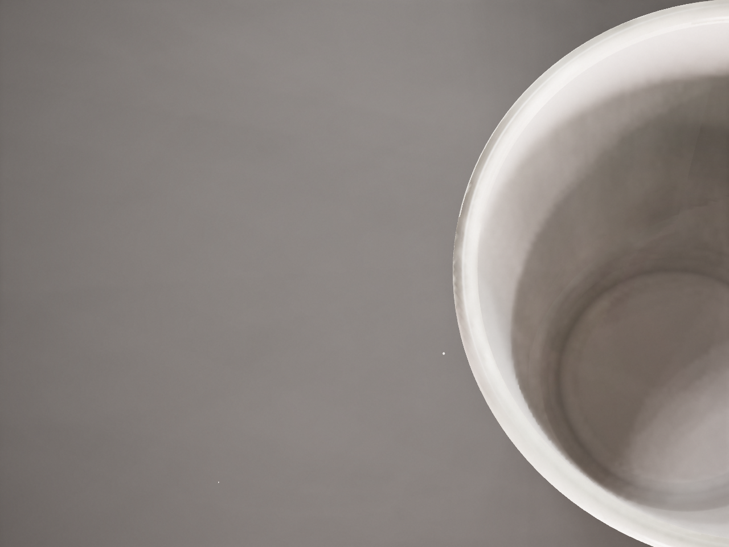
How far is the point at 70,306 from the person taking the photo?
0.32 m

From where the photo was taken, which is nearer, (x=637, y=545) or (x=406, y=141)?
(x=637, y=545)

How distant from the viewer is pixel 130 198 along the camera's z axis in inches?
12.65

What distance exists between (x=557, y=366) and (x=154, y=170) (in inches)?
5.00

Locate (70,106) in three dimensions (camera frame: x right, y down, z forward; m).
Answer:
(-0.086, -0.049, 0.332)

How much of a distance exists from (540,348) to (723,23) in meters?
0.11

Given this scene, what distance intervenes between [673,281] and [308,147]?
10.5cm

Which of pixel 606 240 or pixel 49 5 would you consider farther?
pixel 49 5

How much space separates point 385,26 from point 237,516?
14.1cm

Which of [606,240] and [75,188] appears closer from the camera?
[606,240]

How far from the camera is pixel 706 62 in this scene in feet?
0.61

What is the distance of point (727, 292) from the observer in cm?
27.9

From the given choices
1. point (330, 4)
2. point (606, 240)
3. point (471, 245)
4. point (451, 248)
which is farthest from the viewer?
point (330, 4)

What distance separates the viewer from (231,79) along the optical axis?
324 millimetres

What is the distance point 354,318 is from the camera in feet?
0.99

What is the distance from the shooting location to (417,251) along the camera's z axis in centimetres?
30.3

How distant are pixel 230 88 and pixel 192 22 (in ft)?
0.08

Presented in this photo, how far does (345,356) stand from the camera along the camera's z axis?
0.30m

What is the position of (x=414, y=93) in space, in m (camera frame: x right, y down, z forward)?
(0.014, -0.050, 0.313)

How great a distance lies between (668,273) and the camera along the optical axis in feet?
0.93

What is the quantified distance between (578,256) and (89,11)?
6.72 inches

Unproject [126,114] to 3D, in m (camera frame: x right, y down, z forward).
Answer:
(-0.069, -0.046, 0.328)

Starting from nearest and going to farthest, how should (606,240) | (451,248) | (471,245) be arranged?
(471,245) < (606,240) < (451,248)
